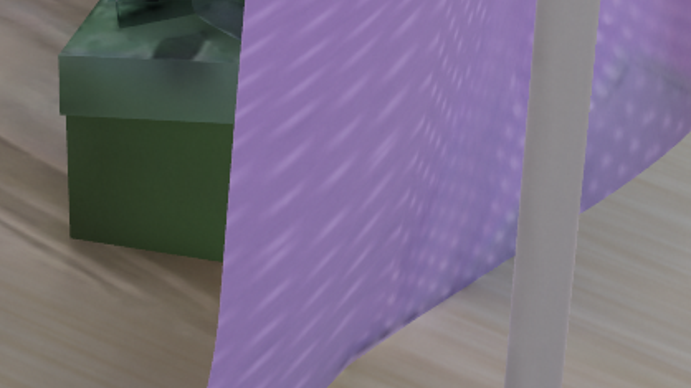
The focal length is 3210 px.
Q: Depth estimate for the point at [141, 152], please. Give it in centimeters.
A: 141 cm
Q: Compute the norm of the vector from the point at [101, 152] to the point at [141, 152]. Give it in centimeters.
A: 2 cm
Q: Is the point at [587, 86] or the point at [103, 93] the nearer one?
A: the point at [587, 86]
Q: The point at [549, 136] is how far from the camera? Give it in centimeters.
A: 103 cm
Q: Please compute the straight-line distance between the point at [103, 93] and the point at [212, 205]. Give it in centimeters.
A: 7 cm
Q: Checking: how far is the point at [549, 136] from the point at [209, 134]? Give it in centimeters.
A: 39 cm
